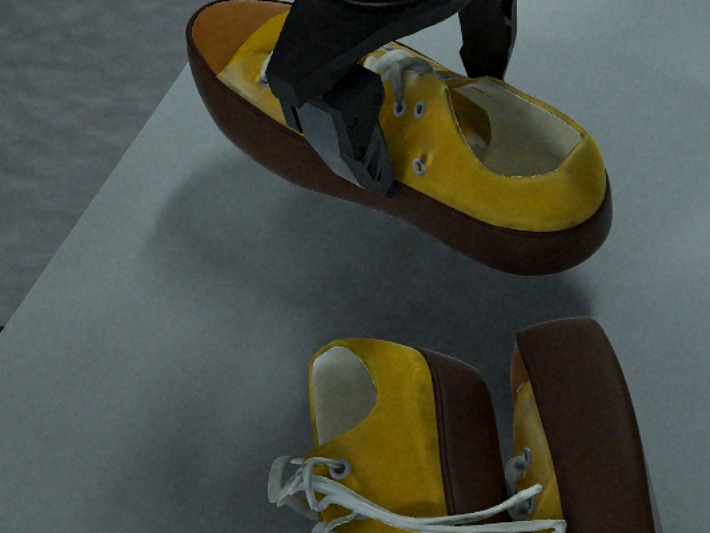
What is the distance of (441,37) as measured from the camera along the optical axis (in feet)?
3.035

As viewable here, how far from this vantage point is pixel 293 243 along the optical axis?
85.9cm

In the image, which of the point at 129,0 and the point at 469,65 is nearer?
the point at 469,65

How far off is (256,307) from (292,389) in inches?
2.13

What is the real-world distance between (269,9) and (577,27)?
167 millimetres

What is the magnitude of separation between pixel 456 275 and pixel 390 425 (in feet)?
0.509

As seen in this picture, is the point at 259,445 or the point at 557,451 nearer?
the point at 557,451

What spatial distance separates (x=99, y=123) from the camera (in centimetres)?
205.2

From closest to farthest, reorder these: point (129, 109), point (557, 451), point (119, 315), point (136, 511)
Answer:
point (557, 451), point (136, 511), point (119, 315), point (129, 109)

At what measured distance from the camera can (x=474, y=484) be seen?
0.676 meters

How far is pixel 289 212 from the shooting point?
0.873m

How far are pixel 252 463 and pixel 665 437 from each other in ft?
0.599

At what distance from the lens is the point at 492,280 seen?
0.818m

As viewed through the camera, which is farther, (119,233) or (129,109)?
(129,109)

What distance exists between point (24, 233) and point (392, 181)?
4.111 feet

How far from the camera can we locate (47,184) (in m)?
2.009

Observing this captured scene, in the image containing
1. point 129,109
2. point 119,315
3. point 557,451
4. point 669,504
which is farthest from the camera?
point 129,109

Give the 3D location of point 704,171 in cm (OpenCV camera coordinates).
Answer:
(16.5, -4.5, 83.0)

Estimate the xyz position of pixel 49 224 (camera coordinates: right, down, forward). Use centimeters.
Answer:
(-34.2, -4.7, 196.8)

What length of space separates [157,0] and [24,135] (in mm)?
246

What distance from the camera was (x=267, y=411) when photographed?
2.626 ft

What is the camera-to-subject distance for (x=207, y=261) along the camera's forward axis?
0.864 metres

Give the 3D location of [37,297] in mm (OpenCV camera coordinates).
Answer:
(-158, 16, 875)
